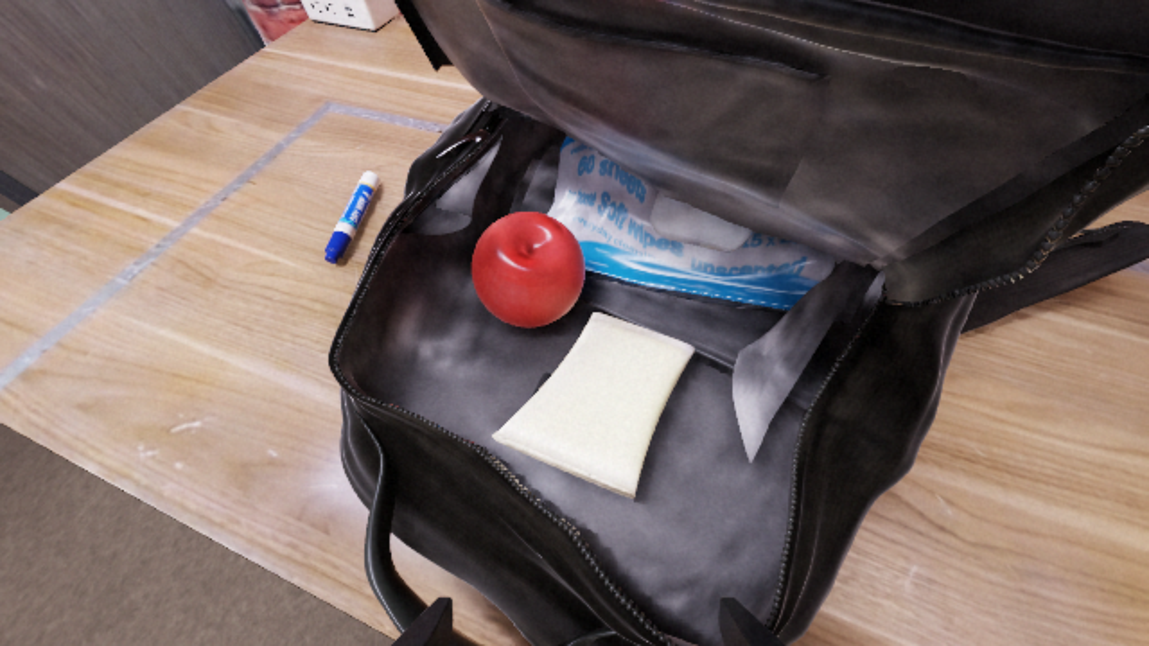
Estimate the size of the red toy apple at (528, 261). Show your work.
Real size ≈ 7.6 cm
Edge pixels: (528, 211), (528, 328)
Size in the image = 328 - 211 = 117 px
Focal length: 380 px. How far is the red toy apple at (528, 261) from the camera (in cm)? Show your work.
Distance from the camera = focal length × real size / size in the image = 380 × 7.6 / 117 = 24.7 cm
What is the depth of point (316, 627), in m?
0.942
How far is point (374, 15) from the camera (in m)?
0.627
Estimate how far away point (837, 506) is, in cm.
18.5
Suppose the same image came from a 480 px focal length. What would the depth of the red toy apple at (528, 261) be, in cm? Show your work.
Distance from the camera = focal length × real size / size in the image = 480 × 7.6 / 117 = 31.2 cm
